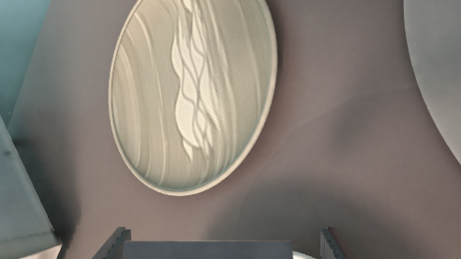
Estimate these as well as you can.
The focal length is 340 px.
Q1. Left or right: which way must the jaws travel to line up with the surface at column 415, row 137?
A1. The answer is right.

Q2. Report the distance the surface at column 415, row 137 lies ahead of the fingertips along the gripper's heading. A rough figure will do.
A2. The surface at column 415, row 137: 0.03 m.

